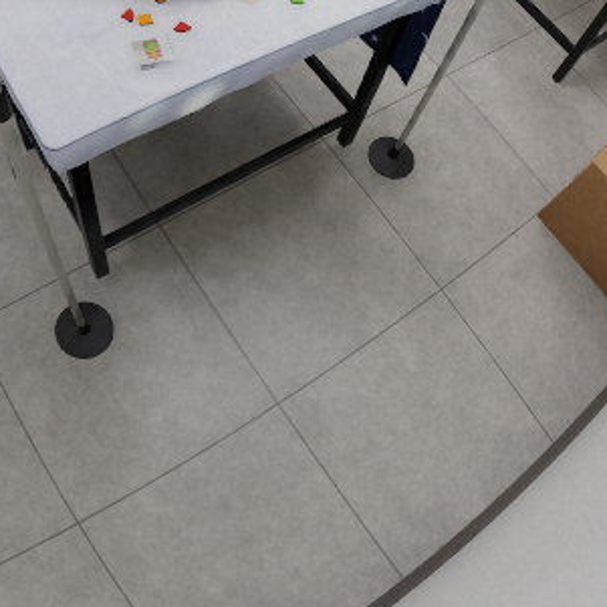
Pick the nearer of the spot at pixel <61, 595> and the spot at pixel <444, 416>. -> The spot at pixel <61, 595>.
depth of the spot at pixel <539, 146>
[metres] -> 2.1 m.
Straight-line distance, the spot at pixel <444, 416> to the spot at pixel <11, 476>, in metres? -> 1.2 m.
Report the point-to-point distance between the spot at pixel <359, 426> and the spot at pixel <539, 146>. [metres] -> 1.2 m.
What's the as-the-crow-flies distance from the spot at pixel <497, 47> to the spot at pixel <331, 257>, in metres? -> 1.2 m.
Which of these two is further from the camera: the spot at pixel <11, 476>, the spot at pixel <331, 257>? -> The spot at pixel <331, 257>.
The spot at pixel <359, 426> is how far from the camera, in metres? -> 1.7 m.
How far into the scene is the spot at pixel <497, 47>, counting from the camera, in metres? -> 2.3 m.
